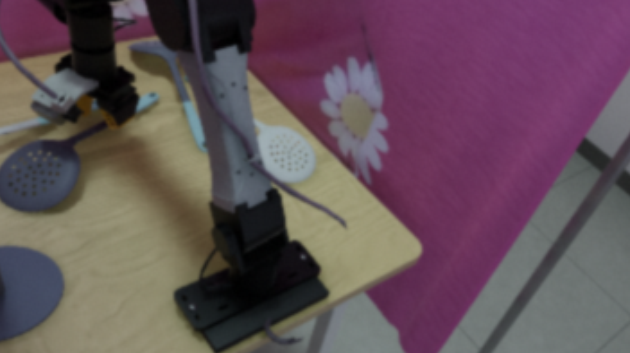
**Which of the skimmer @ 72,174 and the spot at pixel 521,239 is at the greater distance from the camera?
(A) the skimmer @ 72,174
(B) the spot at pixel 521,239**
(B)

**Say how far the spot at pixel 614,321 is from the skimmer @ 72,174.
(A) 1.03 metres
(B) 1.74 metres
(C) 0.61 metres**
(B)

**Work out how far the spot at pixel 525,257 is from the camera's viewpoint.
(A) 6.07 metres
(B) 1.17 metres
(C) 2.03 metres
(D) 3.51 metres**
(C)

